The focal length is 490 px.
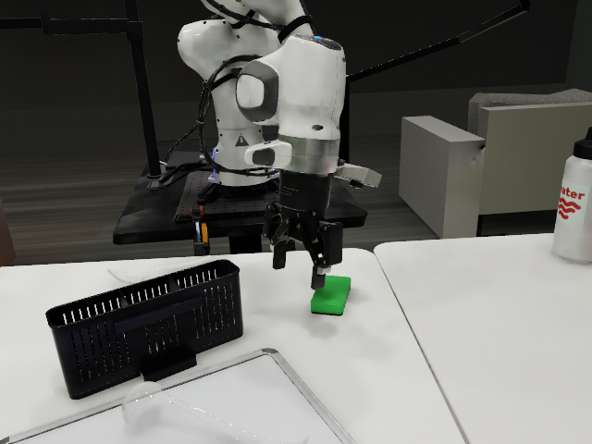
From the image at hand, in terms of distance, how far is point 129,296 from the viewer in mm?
695

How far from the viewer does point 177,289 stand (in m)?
0.69

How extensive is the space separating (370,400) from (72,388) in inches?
15.11

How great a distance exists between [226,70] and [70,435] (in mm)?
839

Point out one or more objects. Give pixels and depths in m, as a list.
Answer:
- black open box [90, 355]: 0.626 m
- clear spoon [133, 279]: 0.949 m
- green eraser [333, 289]: 0.842 m

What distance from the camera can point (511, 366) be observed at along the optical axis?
66.8 centimetres

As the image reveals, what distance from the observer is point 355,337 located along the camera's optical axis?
745mm

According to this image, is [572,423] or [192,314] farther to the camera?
[192,314]

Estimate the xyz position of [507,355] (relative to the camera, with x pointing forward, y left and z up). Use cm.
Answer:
(69.2, -30.1, -19.1)

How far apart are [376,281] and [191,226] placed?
452 mm

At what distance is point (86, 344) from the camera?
24.39 inches

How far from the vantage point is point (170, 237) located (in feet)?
3.63

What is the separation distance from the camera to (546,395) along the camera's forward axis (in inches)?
24.10

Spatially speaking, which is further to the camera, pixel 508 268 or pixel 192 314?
pixel 508 268

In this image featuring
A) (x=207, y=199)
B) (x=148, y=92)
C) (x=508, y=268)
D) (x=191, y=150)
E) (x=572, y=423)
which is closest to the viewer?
(x=572, y=423)

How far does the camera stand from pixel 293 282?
91.7cm

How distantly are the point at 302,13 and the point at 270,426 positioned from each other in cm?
60.9

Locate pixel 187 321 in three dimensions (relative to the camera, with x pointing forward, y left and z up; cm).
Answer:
(69.2, 15.5, -14.2)
